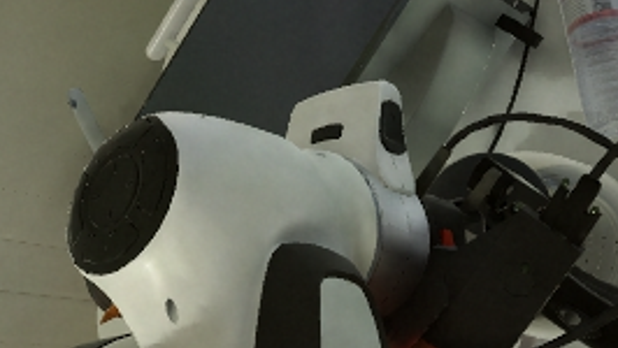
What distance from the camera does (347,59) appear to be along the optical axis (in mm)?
850

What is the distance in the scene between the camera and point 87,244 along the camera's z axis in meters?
0.41

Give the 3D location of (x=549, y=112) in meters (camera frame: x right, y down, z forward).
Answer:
(0.236, -0.060, 0.946)

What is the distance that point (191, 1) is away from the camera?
3.266 feet

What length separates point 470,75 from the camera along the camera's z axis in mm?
912

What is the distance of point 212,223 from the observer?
39.4cm

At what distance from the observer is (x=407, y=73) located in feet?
2.87

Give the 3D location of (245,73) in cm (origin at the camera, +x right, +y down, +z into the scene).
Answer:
(-6.0, -9.5, 92.3)

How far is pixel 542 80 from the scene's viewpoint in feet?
3.14

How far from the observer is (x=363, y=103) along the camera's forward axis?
1.721ft

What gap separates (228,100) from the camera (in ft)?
3.05

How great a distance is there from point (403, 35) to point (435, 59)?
0.04 m

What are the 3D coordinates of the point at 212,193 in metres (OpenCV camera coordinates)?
(-0.038, 0.008, 0.395)
